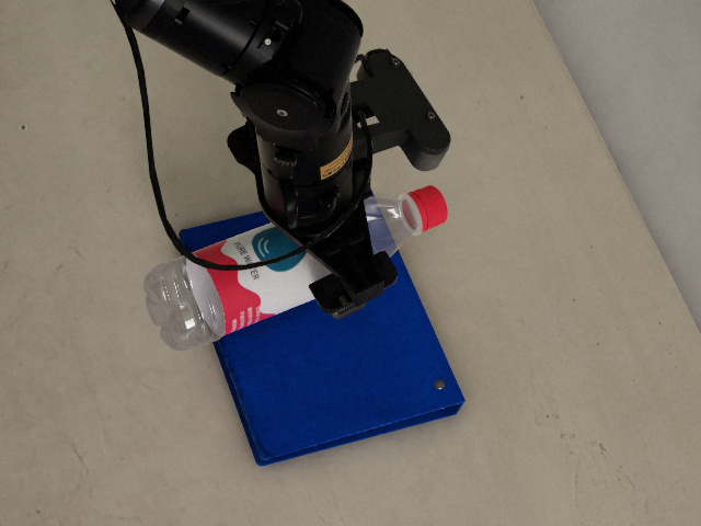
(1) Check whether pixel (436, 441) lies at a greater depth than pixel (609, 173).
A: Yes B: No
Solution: B
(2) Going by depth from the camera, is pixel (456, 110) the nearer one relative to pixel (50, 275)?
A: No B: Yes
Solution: A
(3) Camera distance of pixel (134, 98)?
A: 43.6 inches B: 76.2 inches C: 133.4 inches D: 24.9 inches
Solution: A
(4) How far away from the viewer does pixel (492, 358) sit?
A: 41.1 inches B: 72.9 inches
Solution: A
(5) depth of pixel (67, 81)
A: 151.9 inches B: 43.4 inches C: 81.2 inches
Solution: B
